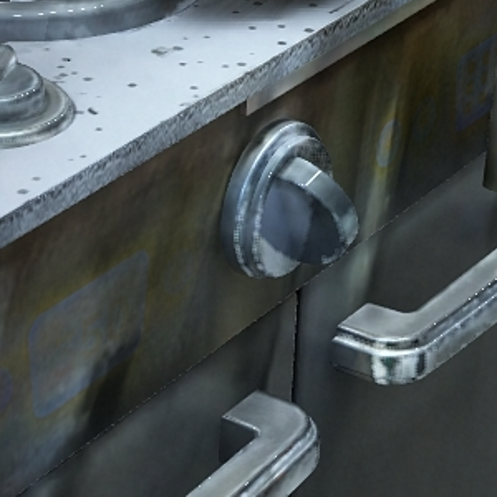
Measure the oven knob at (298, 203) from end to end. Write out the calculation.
Real span ≈ 3.3 cm
Opposite edges: (248, 217), (344, 191)
Apparent span = sqrt((344 - 248)^2 + (217 - 191)^2) = 99 px
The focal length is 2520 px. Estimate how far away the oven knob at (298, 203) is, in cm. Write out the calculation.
Distance = focal length * real span / apparent span = 2520 * 3.3 / 99 = 84.0 cm
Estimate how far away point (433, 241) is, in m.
0.986
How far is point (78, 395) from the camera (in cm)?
77.3
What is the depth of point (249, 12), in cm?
85.5
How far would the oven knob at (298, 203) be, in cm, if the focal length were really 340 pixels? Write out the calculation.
Distance = focal length * real span / apparent span = 340 * 3.3 / 99 = 11.3 cm
